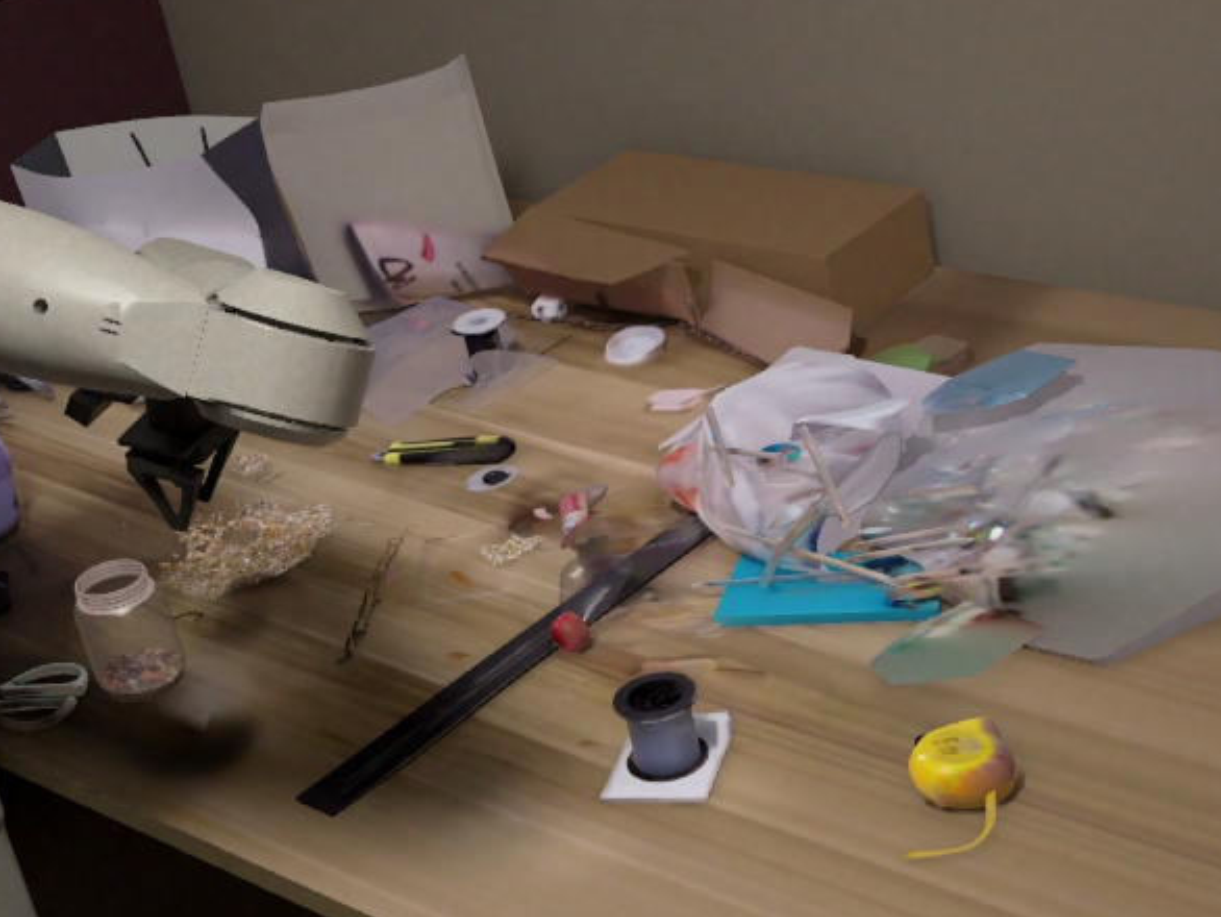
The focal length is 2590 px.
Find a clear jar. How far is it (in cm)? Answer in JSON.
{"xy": [123, 605], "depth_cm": 232.5}
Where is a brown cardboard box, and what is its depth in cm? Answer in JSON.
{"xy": [792, 236], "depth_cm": 271.9}
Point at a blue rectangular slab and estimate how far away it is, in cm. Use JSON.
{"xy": [749, 597], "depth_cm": 227.5}
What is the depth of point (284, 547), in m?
2.568
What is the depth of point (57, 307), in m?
1.712
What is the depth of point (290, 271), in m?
2.755
